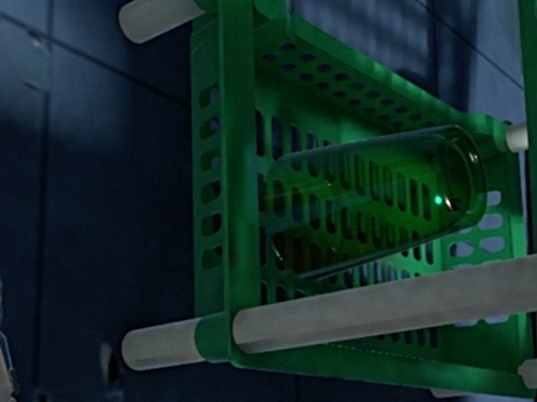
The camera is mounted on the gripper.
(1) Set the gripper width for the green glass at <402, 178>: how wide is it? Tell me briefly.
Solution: That'd be about 6.9 cm.
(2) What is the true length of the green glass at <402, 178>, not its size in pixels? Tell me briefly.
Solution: 13.3 cm end to end.
